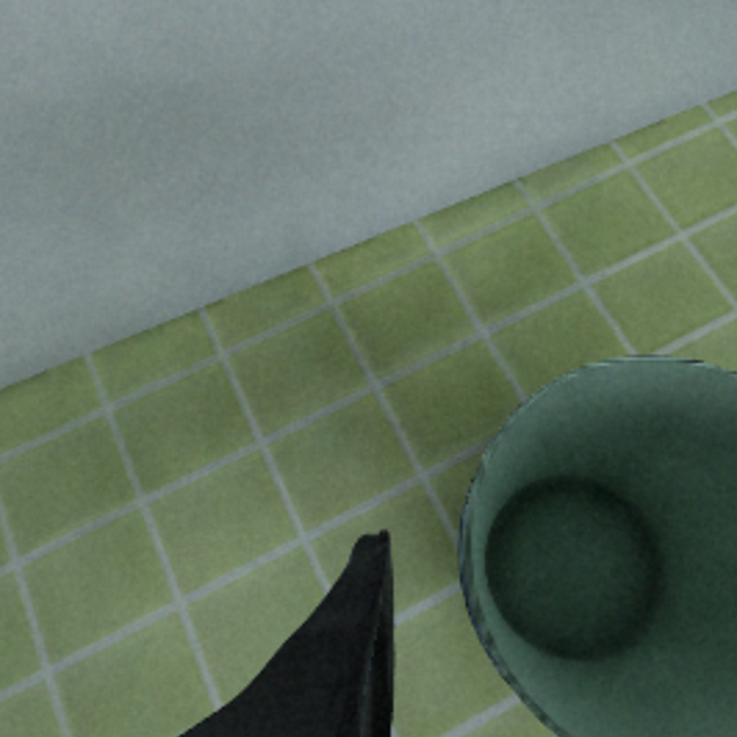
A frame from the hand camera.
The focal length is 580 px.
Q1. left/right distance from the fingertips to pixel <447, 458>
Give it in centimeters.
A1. left by 3.3 centimeters

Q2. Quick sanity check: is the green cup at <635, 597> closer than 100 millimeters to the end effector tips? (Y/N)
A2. Y

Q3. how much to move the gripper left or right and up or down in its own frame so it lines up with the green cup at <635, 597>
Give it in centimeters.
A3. right by 2.1 centimeters / down by 4.4 centimeters

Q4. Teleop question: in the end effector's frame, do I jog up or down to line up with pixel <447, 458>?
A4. down

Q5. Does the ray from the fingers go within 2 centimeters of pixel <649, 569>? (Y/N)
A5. N

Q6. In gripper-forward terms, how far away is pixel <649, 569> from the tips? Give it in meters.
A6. ~0.052 meters

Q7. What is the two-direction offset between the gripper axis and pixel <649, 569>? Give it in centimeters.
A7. right by 2.6 centimeters / down by 3.8 centimeters

